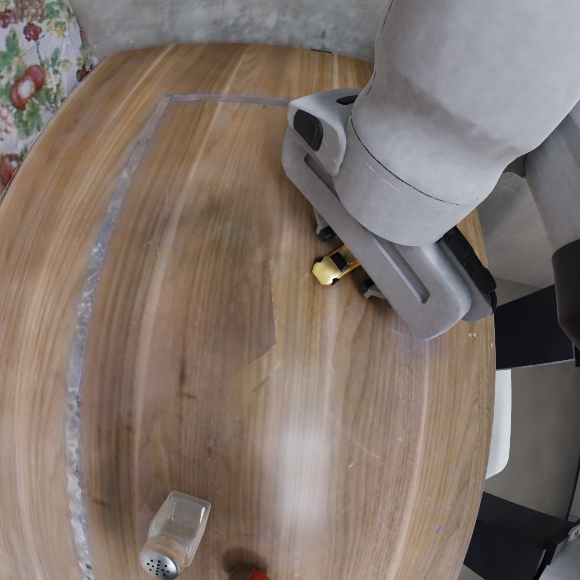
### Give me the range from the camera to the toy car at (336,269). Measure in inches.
The toy car at (336,269) sits about 10.8 inches away.

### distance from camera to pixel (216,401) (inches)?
Its depth is about 9.3 inches.

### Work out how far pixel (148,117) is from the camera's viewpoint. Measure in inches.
I'd estimate 12.9 inches.

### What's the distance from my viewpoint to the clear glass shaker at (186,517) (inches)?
Maybe 6.5 inches.

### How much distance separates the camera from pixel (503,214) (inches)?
I'd estimate 32.2 inches.

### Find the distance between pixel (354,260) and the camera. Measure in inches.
10.7 inches or so.

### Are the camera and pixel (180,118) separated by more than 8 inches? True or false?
true

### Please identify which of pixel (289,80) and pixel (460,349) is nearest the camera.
Pixel (460,349) is the nearer one.

